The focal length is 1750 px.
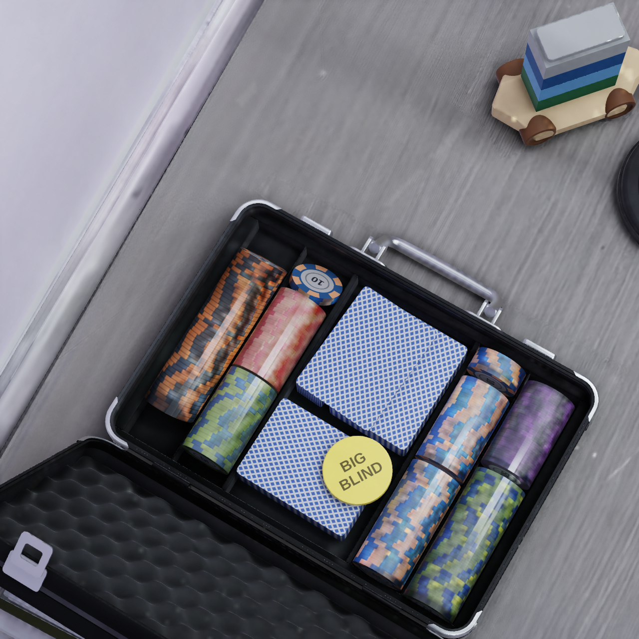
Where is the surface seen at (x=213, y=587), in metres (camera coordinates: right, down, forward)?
(-0.069, 0.174, 1.135)

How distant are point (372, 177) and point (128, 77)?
19.8cm

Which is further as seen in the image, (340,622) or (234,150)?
(234,150)

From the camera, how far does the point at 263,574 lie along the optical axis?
118.8 centimetres

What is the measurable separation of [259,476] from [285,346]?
0.094 metres

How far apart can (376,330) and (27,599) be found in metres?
0.351

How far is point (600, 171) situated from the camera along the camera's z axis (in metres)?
1.324

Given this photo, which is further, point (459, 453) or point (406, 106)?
point (406, 106)

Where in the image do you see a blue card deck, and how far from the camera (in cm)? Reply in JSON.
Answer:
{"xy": [287, 432], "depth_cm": 124.3}

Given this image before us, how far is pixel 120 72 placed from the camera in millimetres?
1258

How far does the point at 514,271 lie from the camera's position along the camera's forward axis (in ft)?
4.272

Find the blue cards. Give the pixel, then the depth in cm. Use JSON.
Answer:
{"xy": [369, 343], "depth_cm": 125.9}

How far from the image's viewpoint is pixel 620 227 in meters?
1.310

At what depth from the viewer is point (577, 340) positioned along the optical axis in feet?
4.217

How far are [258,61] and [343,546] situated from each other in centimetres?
38.5

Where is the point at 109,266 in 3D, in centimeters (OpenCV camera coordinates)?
(-16.0, -4.0, 133.3)

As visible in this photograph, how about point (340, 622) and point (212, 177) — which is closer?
point (340, 622)

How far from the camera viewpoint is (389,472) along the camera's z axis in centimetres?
122.7

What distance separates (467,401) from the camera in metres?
1.230
